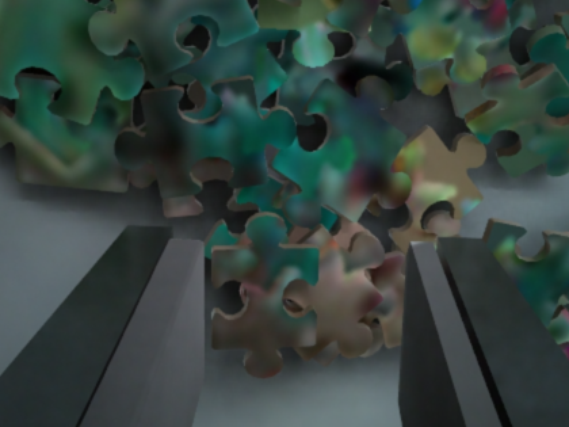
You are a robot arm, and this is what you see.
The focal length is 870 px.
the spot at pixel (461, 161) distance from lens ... 12 cm
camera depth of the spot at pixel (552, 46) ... 11 cm
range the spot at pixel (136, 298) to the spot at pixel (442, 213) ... 6 cm
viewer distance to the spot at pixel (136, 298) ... 6 cm
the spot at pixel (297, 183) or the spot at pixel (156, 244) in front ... the spot at pixel (156, 244)
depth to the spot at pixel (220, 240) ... 11 cm
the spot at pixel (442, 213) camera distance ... 12 cm
